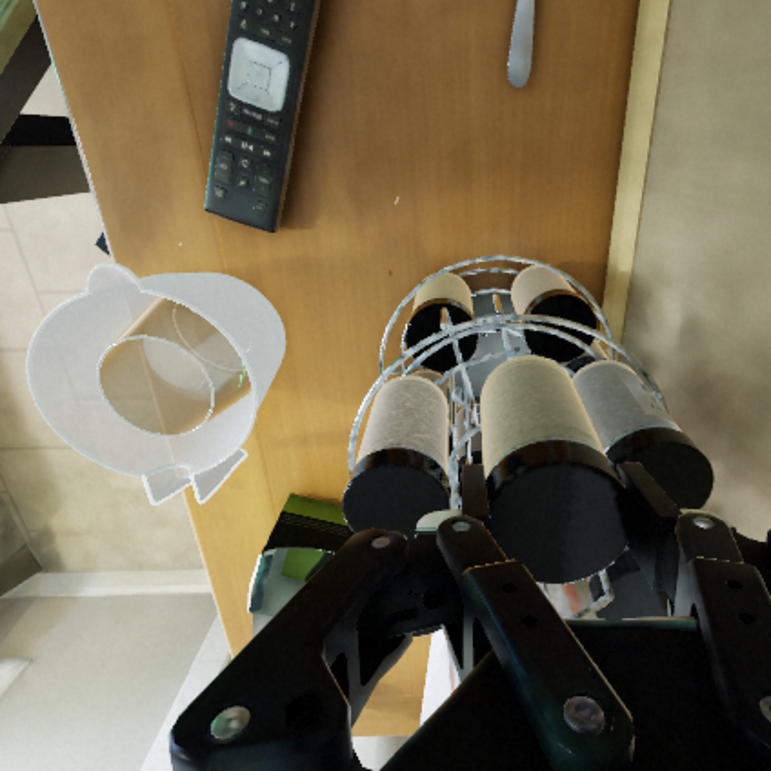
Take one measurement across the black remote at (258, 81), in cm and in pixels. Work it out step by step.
Physical size ≈ 5.0 cm
Endpoints: (222, 75), (303, 90)
Size in the image = √((303 - 222)² + (90 - 75)²) = 82 px
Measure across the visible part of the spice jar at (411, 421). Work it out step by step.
Physical size ≈ 3.9 cm
Endpoints: (369, 417), (446, 426)
Size in the image = √((446 - 369)² + (426 - 417)²) = 78 px
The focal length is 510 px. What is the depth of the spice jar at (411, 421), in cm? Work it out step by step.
Distance from the camera = focal length · physical size / size in the image = 510 · 3.9 / 78 = 25.5 cm
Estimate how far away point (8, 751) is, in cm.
121.3
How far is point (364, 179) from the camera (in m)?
0.374
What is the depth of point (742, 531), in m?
0.248
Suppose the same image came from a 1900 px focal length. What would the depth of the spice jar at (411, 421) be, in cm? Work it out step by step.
Distance from the camera = focal length · physical size / size in the image = 1900 · 3.9 / 78 = 95.0 cm
